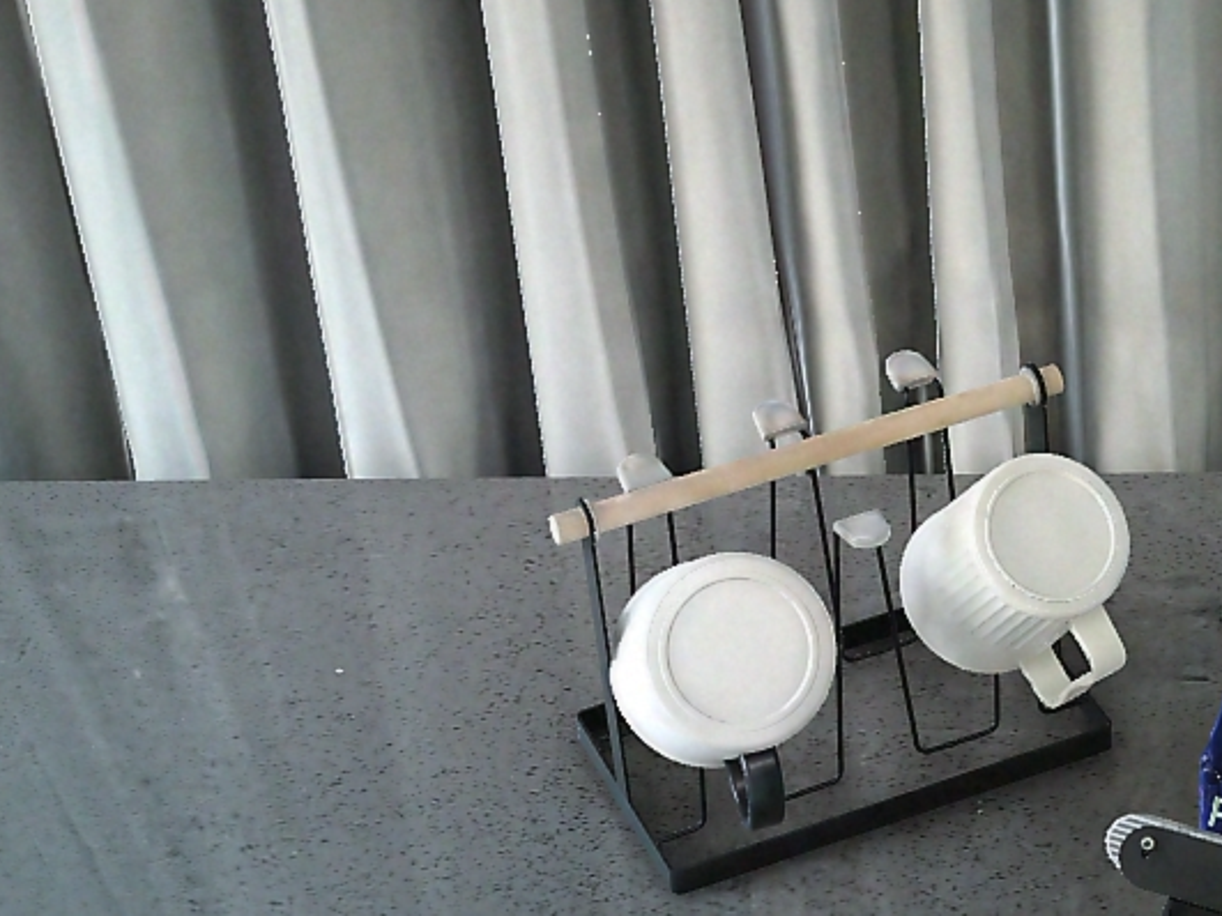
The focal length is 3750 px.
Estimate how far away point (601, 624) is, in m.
1.68
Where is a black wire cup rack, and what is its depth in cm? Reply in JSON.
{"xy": [942, 413], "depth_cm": 169.8}
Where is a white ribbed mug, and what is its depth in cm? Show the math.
Pixel: (1052, 548)
Endpoints: (963, 494), (1101, 678)
Span in the image = sqrt((1101 - 963)**2 + (678 - 494)**2) = 230 px
True span ~ 10.2 cm
Distance from the camera = focal length * true span / span in the image = 3750 * 10.2 / 230 = 166.3 cm
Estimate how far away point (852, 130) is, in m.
1.92
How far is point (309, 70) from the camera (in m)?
1.83
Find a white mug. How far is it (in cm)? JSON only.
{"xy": [765, 673], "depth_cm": 162.5}
